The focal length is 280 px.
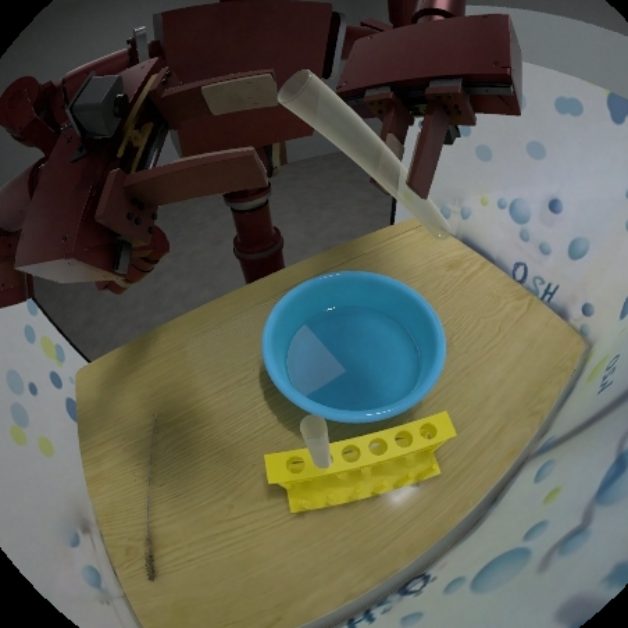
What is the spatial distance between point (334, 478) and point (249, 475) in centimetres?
11.9

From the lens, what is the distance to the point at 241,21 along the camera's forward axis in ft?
0.82

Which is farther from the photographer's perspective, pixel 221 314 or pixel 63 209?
pixel 221 314

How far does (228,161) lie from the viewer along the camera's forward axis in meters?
0.10

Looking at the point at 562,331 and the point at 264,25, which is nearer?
the point at 264,25

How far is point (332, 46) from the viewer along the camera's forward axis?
0.36m

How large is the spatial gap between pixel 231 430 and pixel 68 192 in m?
0.38

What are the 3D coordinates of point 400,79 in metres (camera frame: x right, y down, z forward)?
(0.057, -0.160, 0.140)

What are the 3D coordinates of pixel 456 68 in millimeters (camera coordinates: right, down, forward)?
(87, -152, 112)

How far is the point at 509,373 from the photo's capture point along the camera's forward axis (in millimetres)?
414

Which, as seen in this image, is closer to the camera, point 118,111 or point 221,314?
point 118,111

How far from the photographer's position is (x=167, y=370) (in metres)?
0.47

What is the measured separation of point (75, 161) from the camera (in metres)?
0.10

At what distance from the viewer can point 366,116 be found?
0.21 meters

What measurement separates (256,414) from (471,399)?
0.34 meters

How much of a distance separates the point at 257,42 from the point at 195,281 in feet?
5.50

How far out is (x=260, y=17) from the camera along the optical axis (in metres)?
0.26

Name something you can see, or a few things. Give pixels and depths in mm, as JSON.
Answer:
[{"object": "blue plastic basin", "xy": [317, 327], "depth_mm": 496}, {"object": "yellow test tube rack", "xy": [309, 486], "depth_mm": 330}, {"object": "clear test tube", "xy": [317, 100], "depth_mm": 93}]
